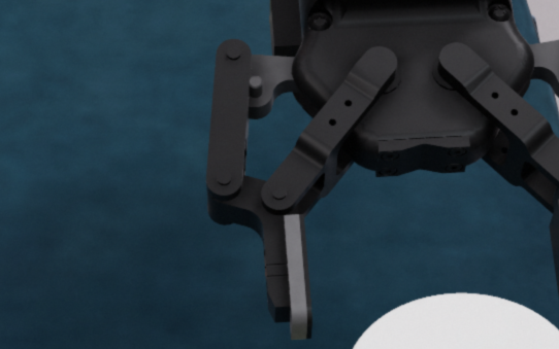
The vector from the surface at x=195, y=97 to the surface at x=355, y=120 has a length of thirty centimetres.
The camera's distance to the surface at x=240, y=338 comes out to eighty-four centimetres.
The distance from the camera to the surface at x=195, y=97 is ninety-six centimetres.
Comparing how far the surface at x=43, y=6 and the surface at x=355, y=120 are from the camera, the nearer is the surface at x=355, y=120.
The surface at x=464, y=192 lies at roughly ninety centimetres from the camera.
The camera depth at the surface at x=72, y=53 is ninety-nine centimetres.
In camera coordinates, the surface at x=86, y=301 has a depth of eighty-six centimetres.
